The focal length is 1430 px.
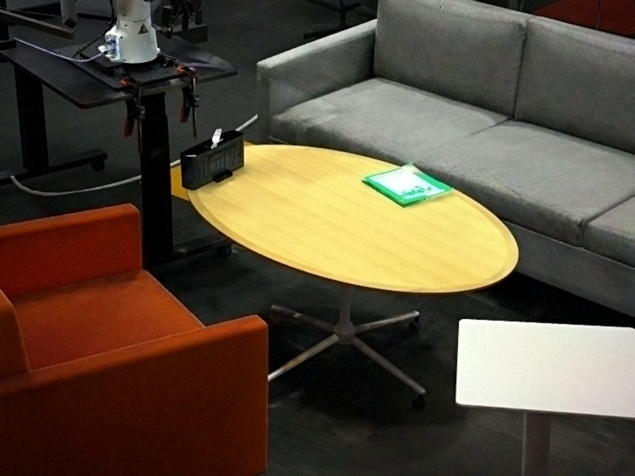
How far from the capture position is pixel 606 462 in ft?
13.461

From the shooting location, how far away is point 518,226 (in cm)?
473.8

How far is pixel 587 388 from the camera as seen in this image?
3.224m

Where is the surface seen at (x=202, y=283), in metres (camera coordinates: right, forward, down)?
(-0.406, 5.073, 0.160)

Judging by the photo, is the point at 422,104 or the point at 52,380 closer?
the point at 52,380

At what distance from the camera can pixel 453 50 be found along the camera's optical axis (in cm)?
546.9

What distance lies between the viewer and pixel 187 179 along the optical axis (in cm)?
444.5

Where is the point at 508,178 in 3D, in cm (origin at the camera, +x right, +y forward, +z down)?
(64.0, 481.0, -19.9)

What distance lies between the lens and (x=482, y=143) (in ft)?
16.718

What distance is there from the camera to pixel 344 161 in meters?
4.678

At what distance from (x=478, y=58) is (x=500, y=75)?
0.115 m

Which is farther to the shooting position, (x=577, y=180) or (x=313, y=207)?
(x=577, y=180)

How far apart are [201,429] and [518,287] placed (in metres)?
1.812

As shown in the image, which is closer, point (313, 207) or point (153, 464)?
point (153, 464)

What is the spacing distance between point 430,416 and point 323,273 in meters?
0.641

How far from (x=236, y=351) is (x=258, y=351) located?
2.57 inches

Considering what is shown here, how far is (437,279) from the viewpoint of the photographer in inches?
155.58
